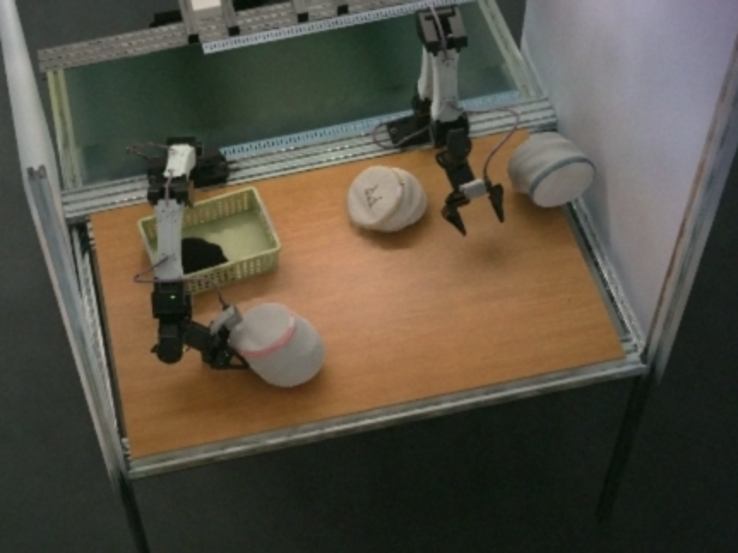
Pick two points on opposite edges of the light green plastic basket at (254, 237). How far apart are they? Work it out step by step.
Physical size ≈ 21.3 cm
Edge pixels: (214, 197), (239, 280)
Size in the image = √((239 − 214)² + (280 − 197)²) = 87 px
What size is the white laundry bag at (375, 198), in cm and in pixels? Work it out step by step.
Physical size ≈ 18.9 cm
Edge pixels: (346, 198), (425, 198)
Size in the image = 425 − 346 = 79 px
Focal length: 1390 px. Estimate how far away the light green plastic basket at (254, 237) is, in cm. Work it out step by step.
Depth = focal length × physical size / size in the image = 1390 × 21.3 / 87 = 340.3 cm
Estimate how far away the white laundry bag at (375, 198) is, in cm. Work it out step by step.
Depth = focal length × physical size / size in the image = 1390 × 18.9 / 79 = 332.5 cm
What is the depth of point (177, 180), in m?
3.080
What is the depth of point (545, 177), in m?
3.173
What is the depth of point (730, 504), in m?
3.635
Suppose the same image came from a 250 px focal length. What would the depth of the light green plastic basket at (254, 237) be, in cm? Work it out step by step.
Depth = focal length × physical size / size in the image = 250 × 21.3 / 87 = 61.2 cm
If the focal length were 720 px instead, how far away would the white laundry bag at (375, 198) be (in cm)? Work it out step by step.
Depth = focal length × physical size / size in the image = 720 × 18.9 / 79 = 172.3 cm
